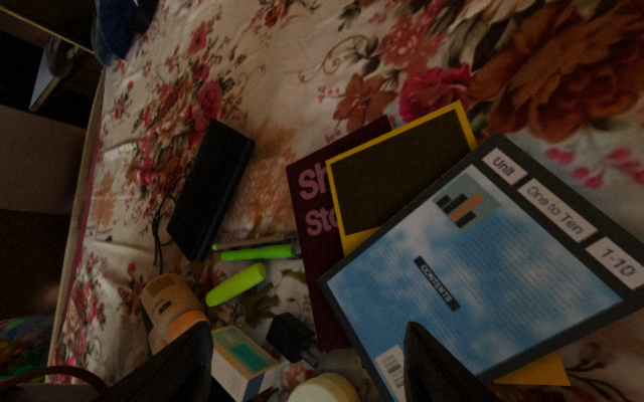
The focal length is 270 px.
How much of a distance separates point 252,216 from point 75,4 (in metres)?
1.037

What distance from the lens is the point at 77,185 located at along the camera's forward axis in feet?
2.455

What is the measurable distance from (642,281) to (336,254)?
0.181 metres

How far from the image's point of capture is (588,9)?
0.185 meters

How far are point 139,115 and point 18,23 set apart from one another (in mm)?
1125

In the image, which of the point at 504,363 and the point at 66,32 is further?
the point at 66,32

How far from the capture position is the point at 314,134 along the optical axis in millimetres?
319

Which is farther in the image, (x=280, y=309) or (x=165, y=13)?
(x=165, y=13)

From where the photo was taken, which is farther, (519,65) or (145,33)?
(145,33)

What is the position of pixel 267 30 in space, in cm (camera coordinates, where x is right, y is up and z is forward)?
(-8.0, 24.8, 38.7)

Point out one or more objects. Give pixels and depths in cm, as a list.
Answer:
- black charger adapter (283, 332): 26.7 cm
- yellow highlighter (216, 298): 33.8 cm
- black cable (156, 231): 48.1 cm
- supplement bottle (165, 290): 35.4 cm
- black wallet (213, 162): 36.7 cm

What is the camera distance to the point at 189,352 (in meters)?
0.078

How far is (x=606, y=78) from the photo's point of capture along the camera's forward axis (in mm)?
177

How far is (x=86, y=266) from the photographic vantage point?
25.44 inches

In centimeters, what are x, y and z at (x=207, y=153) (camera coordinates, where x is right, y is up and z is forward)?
(-16.2, 6.8, 37.9)

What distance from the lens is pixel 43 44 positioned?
1.227m

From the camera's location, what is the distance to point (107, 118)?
73.8 centimetres

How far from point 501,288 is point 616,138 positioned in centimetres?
12.5
